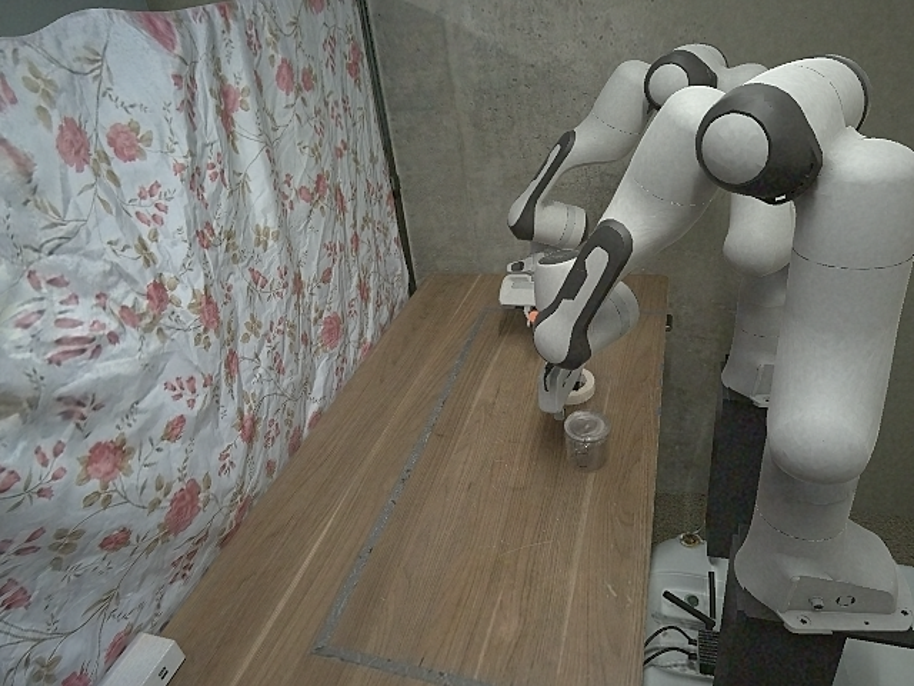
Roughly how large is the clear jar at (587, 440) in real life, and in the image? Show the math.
True size ≈ 11.8 cm
Edges: (587, 408), (587, 473)
Size in the image = 473 − 408 = 65 px
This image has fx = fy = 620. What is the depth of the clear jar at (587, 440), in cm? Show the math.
Distance from the camera = focal length × true size ÷ size in the image = 620 × 11.8 ÷ 65 = 112.6 cm
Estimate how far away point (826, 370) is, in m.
0.659
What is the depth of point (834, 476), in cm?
66.1
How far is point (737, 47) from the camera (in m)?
1.441
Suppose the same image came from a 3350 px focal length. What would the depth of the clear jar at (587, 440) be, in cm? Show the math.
Distance from the camera = focal length × true size ÷ size in the image = 3350 × 11.8 ÷ 65 = 608.2 cm
